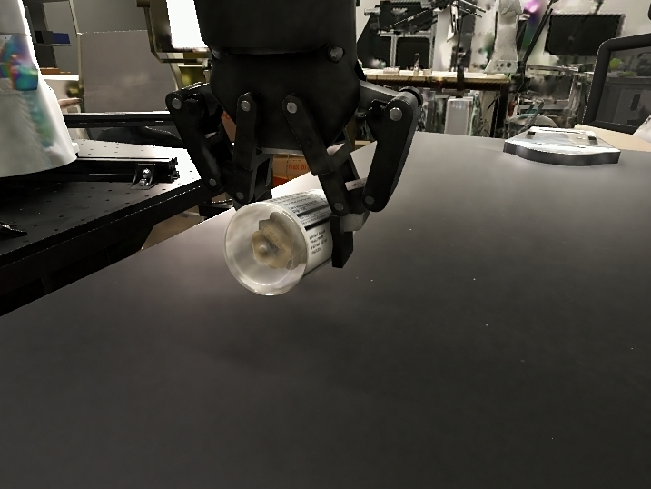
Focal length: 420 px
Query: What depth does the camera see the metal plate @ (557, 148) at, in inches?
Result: 29 inches, roughly.
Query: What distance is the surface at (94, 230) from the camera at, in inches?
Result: The camera is 18 inches from the surface at (94, 230).
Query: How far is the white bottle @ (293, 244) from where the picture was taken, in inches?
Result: It's 8 inches away.
